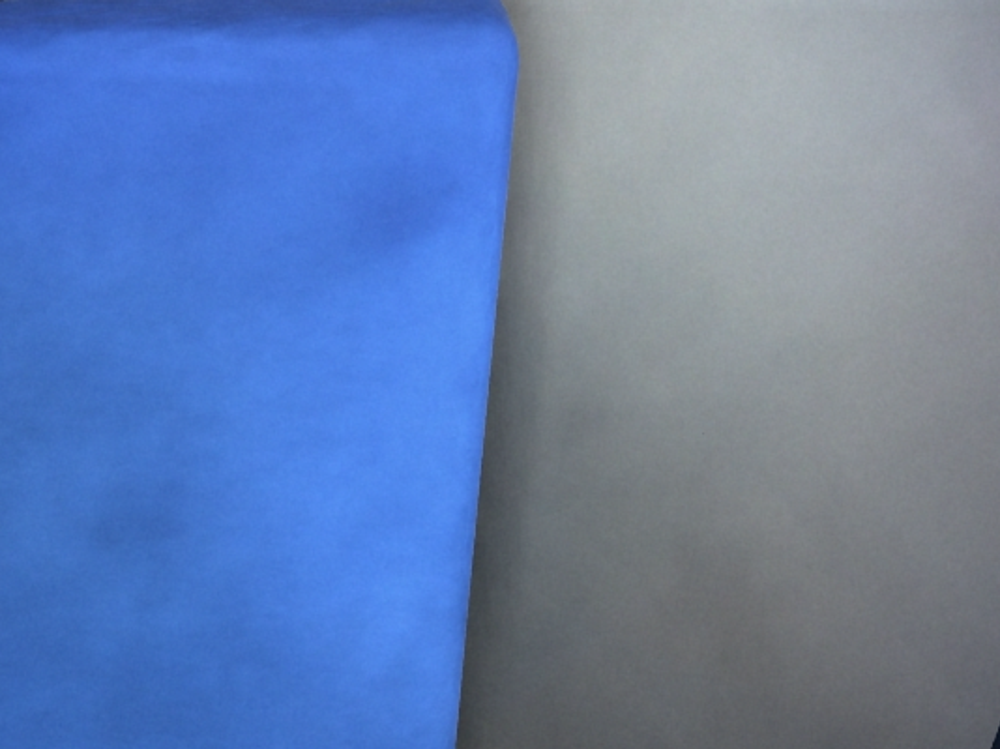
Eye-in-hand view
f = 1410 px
The off-center distance of the surface at 585,678 from the gripper centerline is 3.8 centimeters right.
Centering the tool tip on the surface at 735,75 calls for a sideways translation of 4.4 centimeters right.
